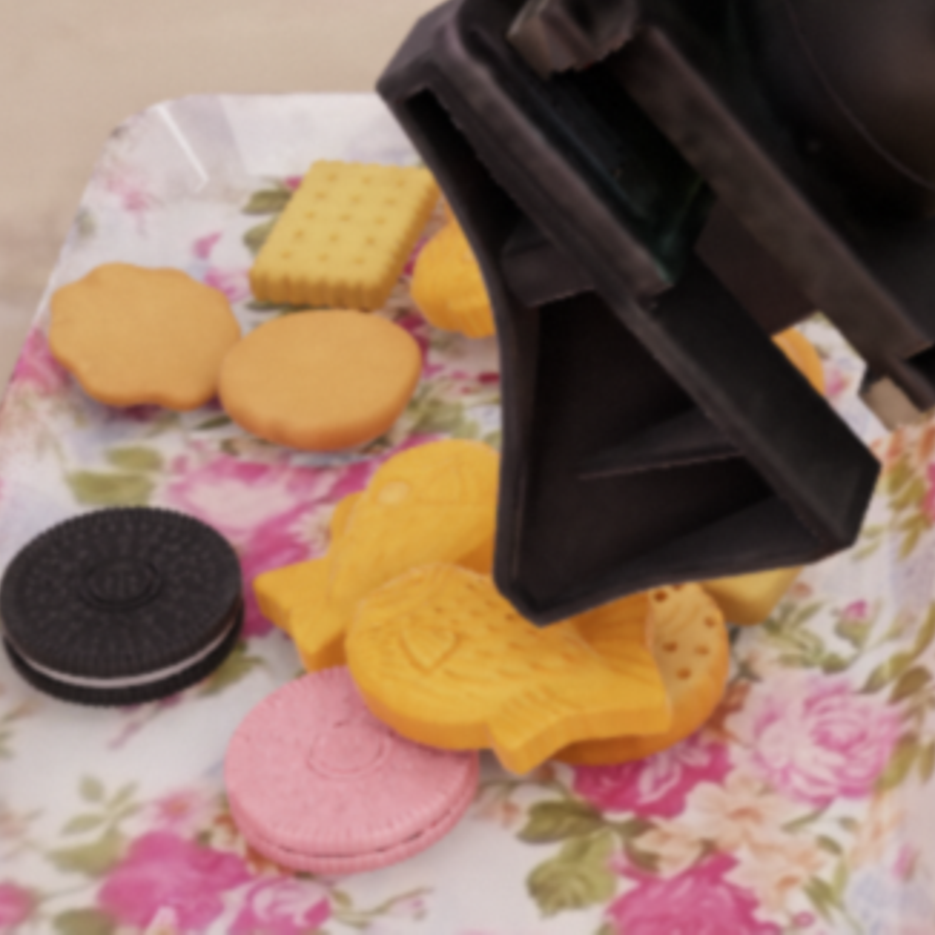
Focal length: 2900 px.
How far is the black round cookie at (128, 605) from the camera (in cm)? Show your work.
Actual size ≈ 4.5 cm
Edges: (0, 622), (243, 591)
Size in pixels = sqrt((243 - 0)^2 + (622 - 591)^2) = 245 px
Distance = focal length * actual size / size in pixels = 2900 * 4.5 / 245 = 53.3 cm
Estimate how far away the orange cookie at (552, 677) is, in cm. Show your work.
Actual size ≈ 6.2 cm
Edges: (344, 649), (667, 694)
Size in pixels = sqrt((667 - 344)^2 + (694 - 649)^2) = 326 px
Distance = focal length * actual size / size in pixels = 2900 * 6.2 / 326 = 55.2 cm
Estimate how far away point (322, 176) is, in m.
0.686
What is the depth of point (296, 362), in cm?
62.2
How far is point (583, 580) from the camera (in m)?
0.486
